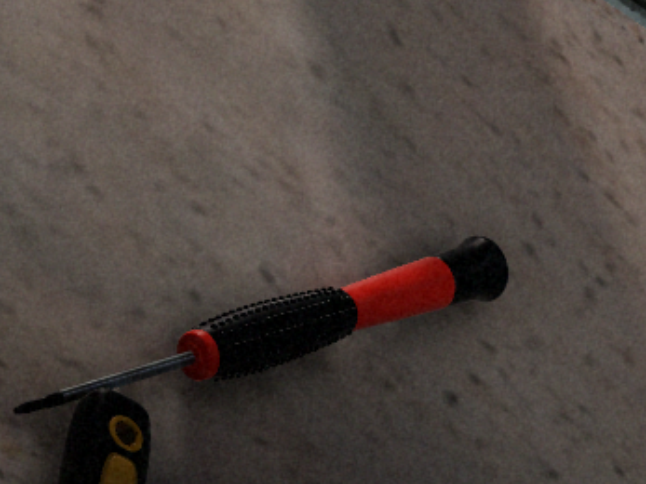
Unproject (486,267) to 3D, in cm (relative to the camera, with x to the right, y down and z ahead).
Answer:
(3.7, 0.6, 80.1)

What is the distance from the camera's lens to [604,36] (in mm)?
898

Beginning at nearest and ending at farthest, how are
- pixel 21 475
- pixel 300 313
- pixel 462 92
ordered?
pixel 21 475 → pixel 300 313 → pixel 462 92

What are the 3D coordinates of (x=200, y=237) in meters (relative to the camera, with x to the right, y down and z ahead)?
(-0.027, -0.001, 0.774)

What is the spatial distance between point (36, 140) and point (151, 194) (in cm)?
2.9

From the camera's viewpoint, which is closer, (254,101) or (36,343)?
(36,343)

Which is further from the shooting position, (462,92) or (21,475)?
(462,92)

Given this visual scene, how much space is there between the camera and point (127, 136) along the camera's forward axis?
2.549 ft

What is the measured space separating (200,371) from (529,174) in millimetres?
139

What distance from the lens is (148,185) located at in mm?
773

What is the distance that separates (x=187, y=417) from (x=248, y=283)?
0.04m

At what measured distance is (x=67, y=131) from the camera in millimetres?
767

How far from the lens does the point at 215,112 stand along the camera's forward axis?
79.8 centimetres

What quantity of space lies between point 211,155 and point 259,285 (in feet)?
0.11

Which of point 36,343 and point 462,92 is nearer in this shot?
point 36,343

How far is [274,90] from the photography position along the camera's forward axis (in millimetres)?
813

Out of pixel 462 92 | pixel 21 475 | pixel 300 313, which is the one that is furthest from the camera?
pixel 462 92

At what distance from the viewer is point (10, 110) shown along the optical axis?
29.93 inches

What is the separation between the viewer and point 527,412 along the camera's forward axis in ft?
2.64

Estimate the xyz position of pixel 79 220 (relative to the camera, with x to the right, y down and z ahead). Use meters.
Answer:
(-0.051, -0.005, 0.755)

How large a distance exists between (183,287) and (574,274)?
0.12 metres

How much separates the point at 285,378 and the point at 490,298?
0.06 metres

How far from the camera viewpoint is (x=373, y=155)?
2.695ft
